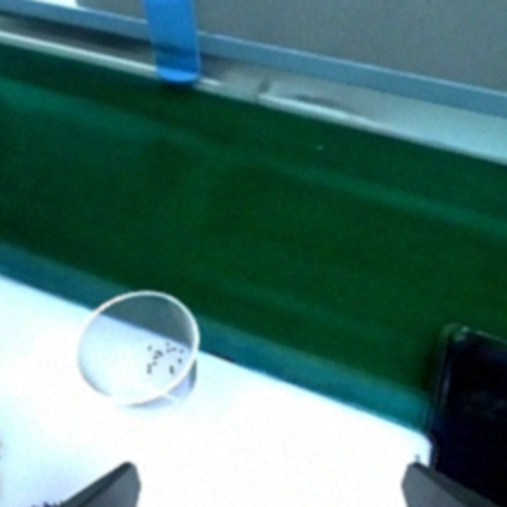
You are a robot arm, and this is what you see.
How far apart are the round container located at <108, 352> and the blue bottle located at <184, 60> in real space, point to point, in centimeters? The 3D distance between the round container located at <108, 352> and the blue bottle located at <184, 60> comes to 37.9 cm.
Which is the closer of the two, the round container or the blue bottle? When the round container and the blue bottle are compared by distance to the camera, the closer is the round container.
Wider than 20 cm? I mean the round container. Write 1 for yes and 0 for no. 0
